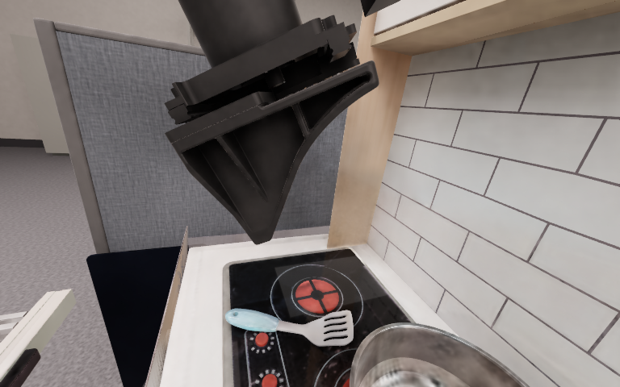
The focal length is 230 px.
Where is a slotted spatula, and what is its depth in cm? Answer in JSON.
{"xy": [272, 326], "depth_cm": 21.6}
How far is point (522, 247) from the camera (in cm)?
18.7
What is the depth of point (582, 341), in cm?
15.7
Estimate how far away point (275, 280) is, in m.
0.283
